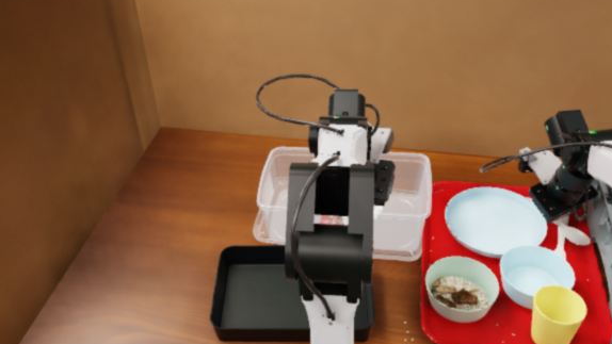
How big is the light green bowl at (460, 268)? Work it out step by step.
Physical span ≈ 11.6 cm
Edges: (427, 289), (498, 289)
Apparent span = 498 − 427 = 71 px
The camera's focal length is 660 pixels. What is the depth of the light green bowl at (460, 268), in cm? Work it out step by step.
Depth = focal length × physical span / apparent span = 660 × 11.6 / 71 = 107.8 cm
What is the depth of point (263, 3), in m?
1.364
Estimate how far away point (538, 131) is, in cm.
139.0
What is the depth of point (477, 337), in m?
1.073
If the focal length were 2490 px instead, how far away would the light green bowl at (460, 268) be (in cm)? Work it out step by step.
Depth = focal length × physical span / apparent span = 2490 × 11.6 / 71 = 406.8 cm
